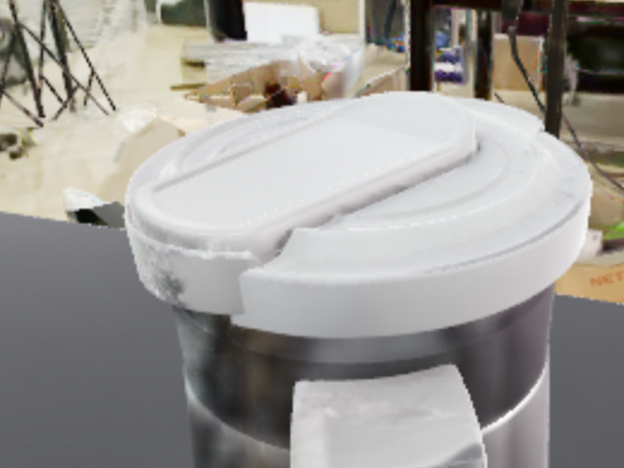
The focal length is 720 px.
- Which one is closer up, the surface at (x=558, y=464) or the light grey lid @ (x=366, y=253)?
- the light grey lid @ (x=366, y=253)
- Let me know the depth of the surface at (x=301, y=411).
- 4.4 inches
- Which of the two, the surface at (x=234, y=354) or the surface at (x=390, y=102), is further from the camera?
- the surface at (x=390, y=102)
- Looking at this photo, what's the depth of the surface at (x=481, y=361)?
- 4.7 inches
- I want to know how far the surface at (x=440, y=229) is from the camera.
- 4.3 inches
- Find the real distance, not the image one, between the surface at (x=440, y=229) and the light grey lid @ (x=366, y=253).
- 0.5 inches
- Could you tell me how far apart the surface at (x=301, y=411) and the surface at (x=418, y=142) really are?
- 2.2 inches
